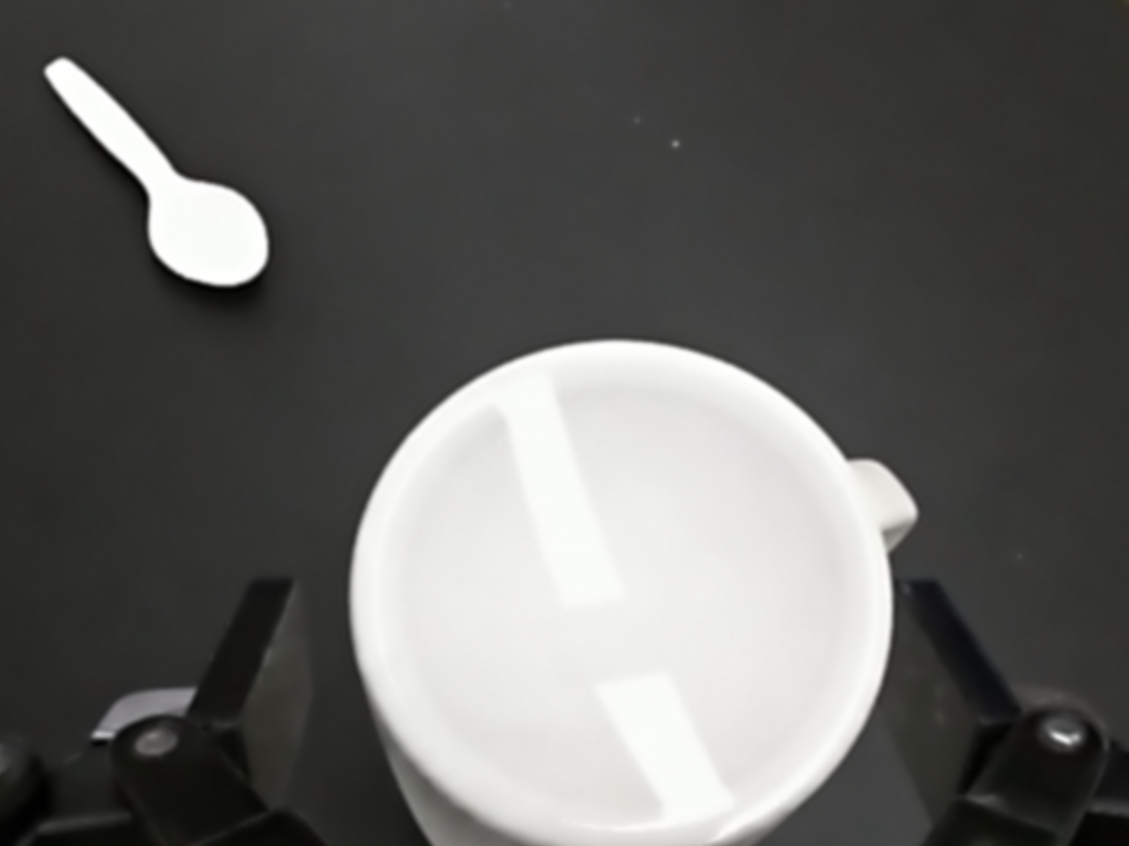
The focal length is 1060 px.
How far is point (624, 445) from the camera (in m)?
0.138
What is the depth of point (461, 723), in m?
0.123
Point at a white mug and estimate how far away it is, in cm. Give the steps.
Pixel: (533, 645)
Endpoints: (349, 617), (892, 610)
Size in the image = sqrt((892 - 349)**2 + (617 - 610)**2) = 543 px
Actual size ~ 6.7 cm
Distance from the camera = focal length * actual size / size in the image = 1060 * 6.7 / 543 = 13.1 cm
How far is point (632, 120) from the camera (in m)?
0.329
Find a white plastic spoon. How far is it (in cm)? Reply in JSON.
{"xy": [211, 244], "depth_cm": 30.7}
